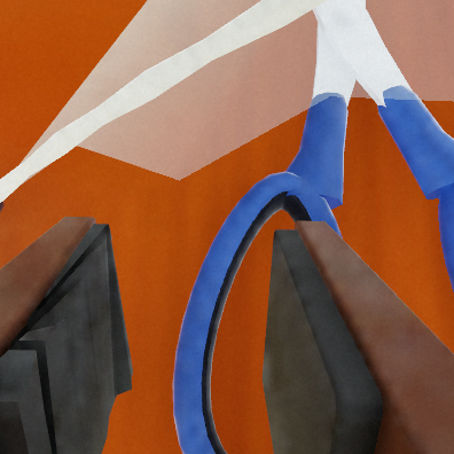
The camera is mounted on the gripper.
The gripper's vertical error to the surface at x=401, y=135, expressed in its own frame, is 2 cm up.
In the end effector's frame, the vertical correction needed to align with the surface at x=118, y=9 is 4 cm up.
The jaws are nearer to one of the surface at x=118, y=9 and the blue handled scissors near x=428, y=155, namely the blue handled scissors near x=428, y=155.
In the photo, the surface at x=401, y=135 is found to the right of the gripper.
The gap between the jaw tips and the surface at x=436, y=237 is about 6 cm.
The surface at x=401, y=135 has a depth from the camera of 10 cm.
